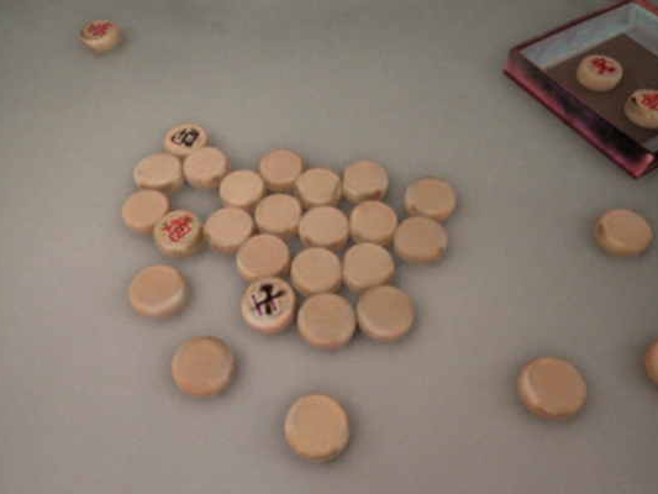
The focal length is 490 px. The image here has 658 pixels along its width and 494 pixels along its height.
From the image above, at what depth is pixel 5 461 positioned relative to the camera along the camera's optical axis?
0.681 feet

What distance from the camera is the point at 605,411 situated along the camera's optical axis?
216 mm

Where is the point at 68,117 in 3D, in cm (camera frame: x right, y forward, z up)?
(-16.9, 31.8, 8.4)

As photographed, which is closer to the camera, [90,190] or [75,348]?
[75,348]

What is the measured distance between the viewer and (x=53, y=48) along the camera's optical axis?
0.356 m

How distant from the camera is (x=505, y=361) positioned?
0.752 feet

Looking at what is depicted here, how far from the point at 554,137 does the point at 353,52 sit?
150 mm

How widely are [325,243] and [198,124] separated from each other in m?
0.128

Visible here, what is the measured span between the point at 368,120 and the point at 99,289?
0.616 ft

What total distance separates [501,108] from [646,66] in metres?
0.114

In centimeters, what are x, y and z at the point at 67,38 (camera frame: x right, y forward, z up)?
(-19.4, 36.2, 15.4)

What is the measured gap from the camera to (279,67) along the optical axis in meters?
0.344

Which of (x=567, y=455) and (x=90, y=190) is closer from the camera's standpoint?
(x=567, y=455)

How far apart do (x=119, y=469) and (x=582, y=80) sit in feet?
1.145

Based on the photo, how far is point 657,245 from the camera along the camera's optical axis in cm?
26.3

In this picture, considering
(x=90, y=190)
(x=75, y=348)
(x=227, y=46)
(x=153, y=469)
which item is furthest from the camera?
(x=227, y=46)

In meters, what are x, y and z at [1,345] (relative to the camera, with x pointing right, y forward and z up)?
(-0.157, 0.235, -0.047)

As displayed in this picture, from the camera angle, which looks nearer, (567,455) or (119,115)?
(567,455)

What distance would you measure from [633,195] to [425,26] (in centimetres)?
19.1

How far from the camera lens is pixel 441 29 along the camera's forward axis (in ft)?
1.200

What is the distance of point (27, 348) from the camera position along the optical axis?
9.21 inches

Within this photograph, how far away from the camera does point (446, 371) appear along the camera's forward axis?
22.7 cm

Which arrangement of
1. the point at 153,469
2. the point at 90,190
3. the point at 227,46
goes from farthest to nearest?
the point at 227,46 > the point at 90,190 > the point at 153,469
